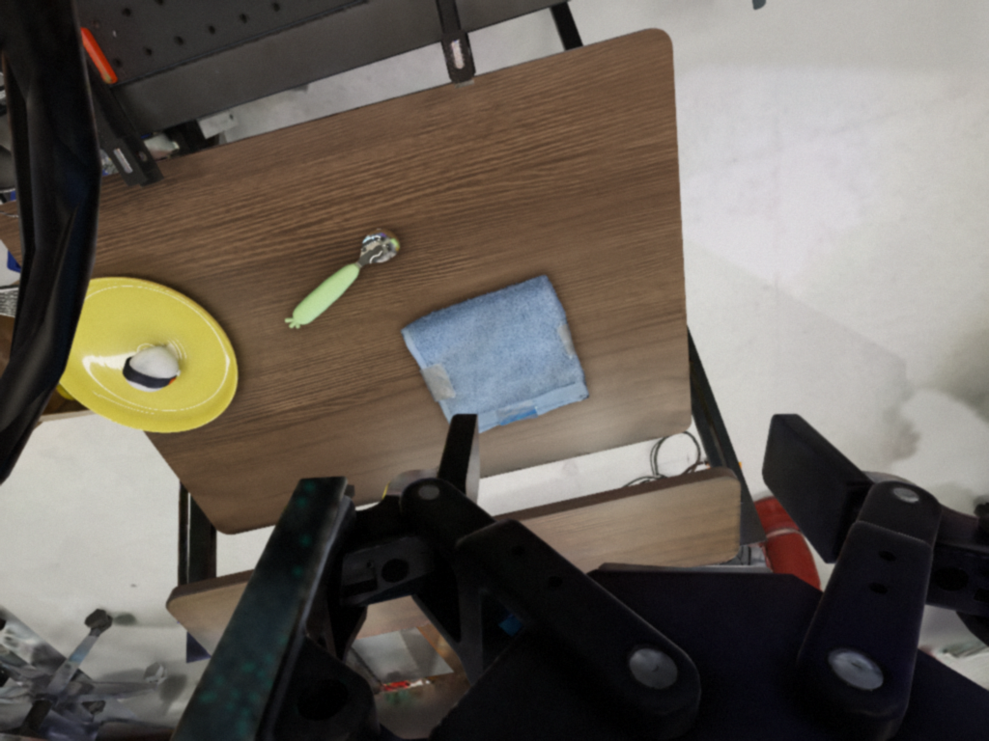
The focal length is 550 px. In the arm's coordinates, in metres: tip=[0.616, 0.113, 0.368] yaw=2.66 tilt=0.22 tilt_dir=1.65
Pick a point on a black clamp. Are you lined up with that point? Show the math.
Black clamp: at (454, 47)
Spot straight below the gripper: (501, 159)
Gap right in the picture ≈ -0.039 m
Gap up in the picture ≈ 0.091 m
Picture right, in the arm's axes = (cos(yaw), sin(yaw)) = (cos(2.66), sin(2.66)) = (-0.886, 0.463)
Picture up, in the arm's axes = (-sin(yaw), cos(yaw)) = (-0.463, -0.886)
Move = gap right · picture right + gap up · picture up = -0.039 · (-0.886, 0.463) + 0.091 · (-0.463, -0.886) = (-0.008, -0.099) m
New position = tip + move = (0.616, 0.113) + (-0.008, -0.099) = (0.608, 0.014) m
Distance to move = √((-0.008)² + (-0.099)²) = 0.099 m
Lined up (within 0.02 m)? 0.099 ≥ 0.02, so no
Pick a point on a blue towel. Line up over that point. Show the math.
Blue towel: at (511, 363)
Spot straight below the gripper: (501, 159)
Gap right in the picture ≈ 0.005 m
Gap up in the picture ≈ -0.215 m
Picture right, in the arm's axes = (cos(yaw), sin(yaw)) = (cos(2.66), sin(2.66)) = (-0.886, 0.463)
Picture up, in the arm's axes = (-sin(yaw), cos(yaw)) = (-0.463, -0.886)
Move = gap right · picture right + gap up · picture up = 0.005 · (-0.886, 0.463) + (-0.215) · (-0.463, -0.886) = (0.095, 0.193) m
New position = tip + move = (0.616, 0.113) + (0.095, 0.193) = (0.711, 0.306) m
Distance to move = √(0.095² + 0.193²) = 0.215 m
Lined up already (within 0.02 m)? 0.215 ≥ 0.02, so no
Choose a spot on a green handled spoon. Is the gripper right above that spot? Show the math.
Green handled spoon: at (371, 250)
Spot straight below the gripper: (501, 159)
Gap right in the picture ≈ -0.130 m
Gap up in the picture ≈ -0.078 m
Picture right, in the arm's axes = (cos(yaw), sin(yaw)) = (cos(2.66), sin(2.66)) = (-0.886, 0.463)
Picture up, in the arm's axes = (-sin(yaw), cos(yaw)) = (-0.463, -0.886)
Move = gap right · picture right + gap up · picture up = -0.130 · (-0.886, 0.463) + (-0.078) · (-0.463, -0.886) = (0.151, 0.009) m
New position = tip + move = (0.616, 0.113) + (0.151, 0.009) = (0.767, 0.122) m
Distance to move = √(0.151² + 0.009²) = 0.151 m
Lined up (within 0.02 m)? 0.151 ≥ 0.02, so no
